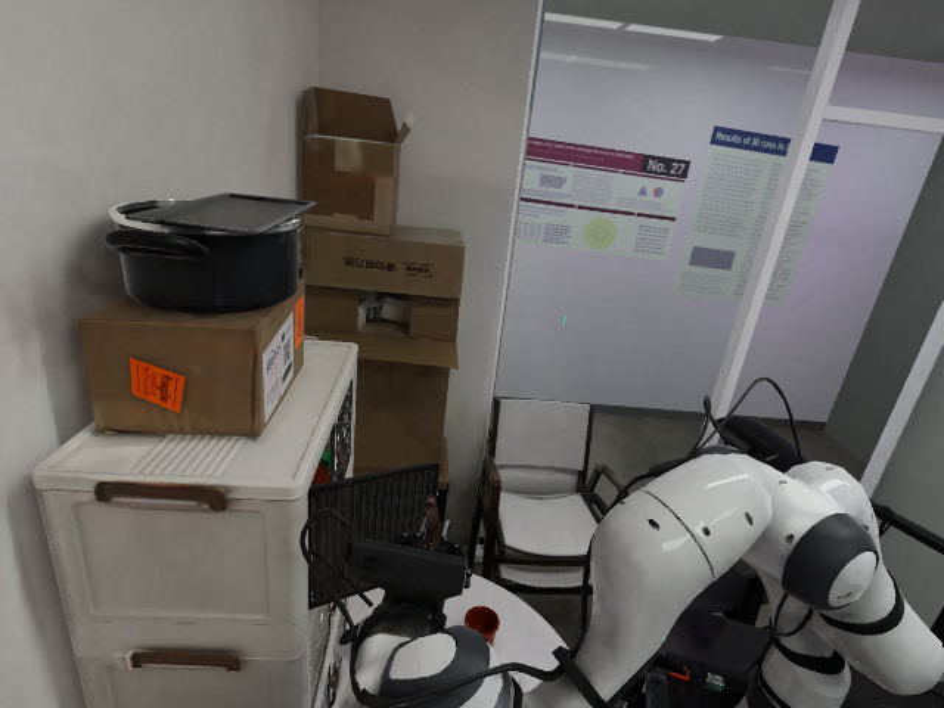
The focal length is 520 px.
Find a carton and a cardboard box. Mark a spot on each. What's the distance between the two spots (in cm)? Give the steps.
Carton: pixel (354, 137), depth ≈ 176.8 cm
Cardboard box: pixel (133, 344), depth ≈ 63.0 cm
Gap in the image plane ≈ 72.0 cm
Depth gap = 176.8 - 63.0 = 113.8 cm
Total distance = √(gap in the image plane² + depth gap²) = √(72.0² + 113.8²) = 134.7 cm
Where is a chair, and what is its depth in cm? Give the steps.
Location: (553, 422)
Opposite edges: (548, 566), (554, 401)
Apparent span = √((554 - 548)² + (566 - 401)²) = 165 px
True span ≈ 68.4 cm
Distance from the camera = focal length · true span / apparent span = 520 · 68.4 / 165 = 215.6 cm
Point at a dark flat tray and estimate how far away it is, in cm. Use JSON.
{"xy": [227, 207], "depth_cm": 75.5}
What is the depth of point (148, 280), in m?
0.646
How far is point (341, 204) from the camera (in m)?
1.648
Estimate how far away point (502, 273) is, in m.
2.085
